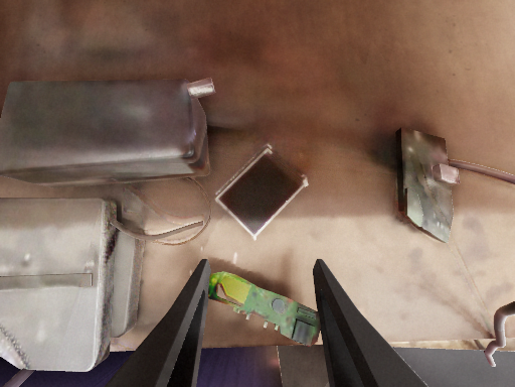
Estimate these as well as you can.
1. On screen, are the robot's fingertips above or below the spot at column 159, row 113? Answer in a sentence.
In the picture, the robot's fingertips are below the spot at column 159, row 113.
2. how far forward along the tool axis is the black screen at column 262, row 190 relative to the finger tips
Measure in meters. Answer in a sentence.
Along where the gripper points, the separation between its tips and the black screen at column 262, row 190 is 0.057 m.
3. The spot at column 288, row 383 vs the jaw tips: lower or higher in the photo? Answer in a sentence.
The spot at column 288, row 383 is lower in the photo.
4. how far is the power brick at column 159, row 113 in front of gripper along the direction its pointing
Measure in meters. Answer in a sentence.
The approach depth from the fingertips to the power brick at column 159, row 113 is about 0.069 m.
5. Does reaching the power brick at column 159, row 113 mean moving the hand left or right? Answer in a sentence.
To bring the tool in line with the power brick at column 159, row 113, nudge it left.
